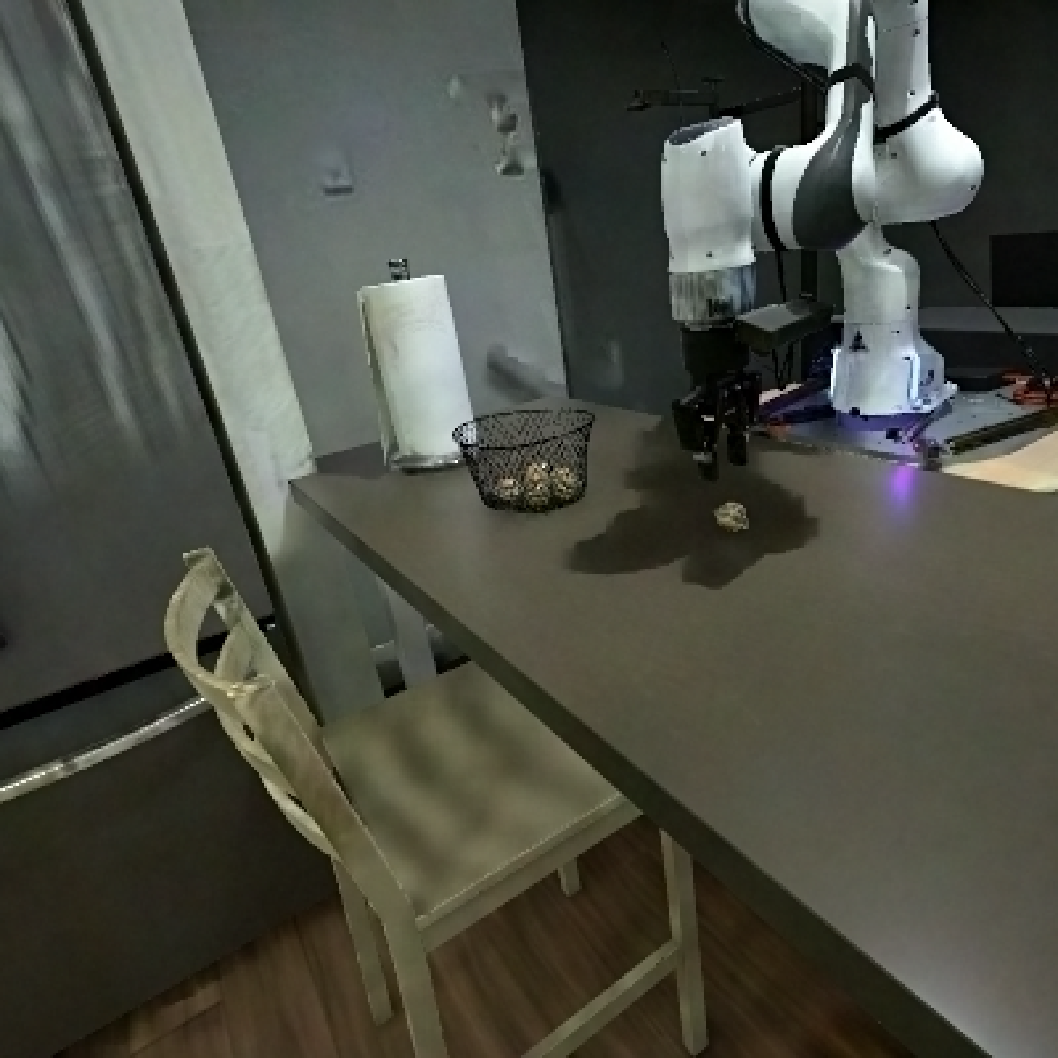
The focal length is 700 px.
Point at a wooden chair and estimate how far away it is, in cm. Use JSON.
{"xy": [443, 837], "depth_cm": 83.9}
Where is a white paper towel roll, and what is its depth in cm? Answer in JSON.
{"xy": [419, 355], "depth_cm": 112.5}
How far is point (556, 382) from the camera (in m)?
2.32
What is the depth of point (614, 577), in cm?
75.3
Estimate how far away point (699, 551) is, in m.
0.79
